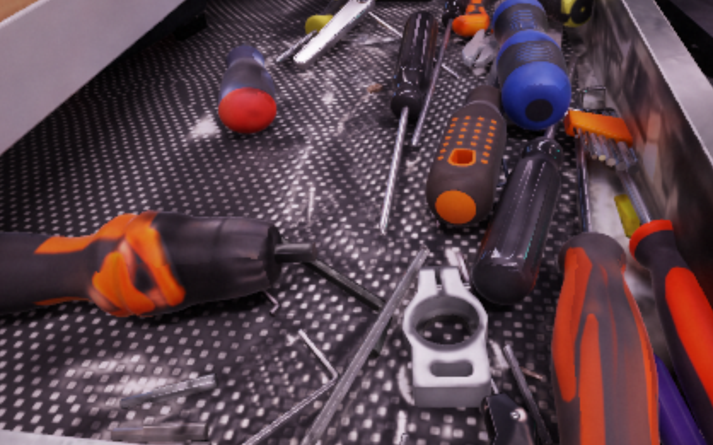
- the black screwdriver handle at pixel 500,254 range from camera: 20.4 cm
- depth to the silver clamp at pixel 469,369: 18.7 cm
- depth to the point at 318,222: 26.6 cm
- the point at 161,58 depth (from camera): 42.5 cm
- depth of the point at 522,391: 18.6 cm
- Euclidean distance the black screwdriver handle at pixel 500,254 to the point at 161,58: 32.7 cm
